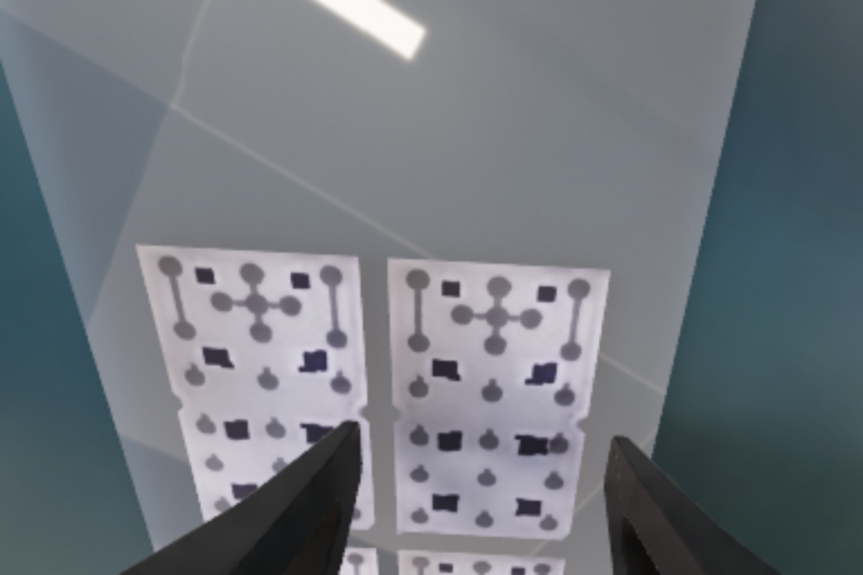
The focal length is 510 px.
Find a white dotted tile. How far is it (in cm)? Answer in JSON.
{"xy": [508, 359], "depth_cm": 10.9}
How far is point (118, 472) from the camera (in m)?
0.131
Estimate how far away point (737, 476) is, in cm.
12.6
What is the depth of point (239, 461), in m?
0.123
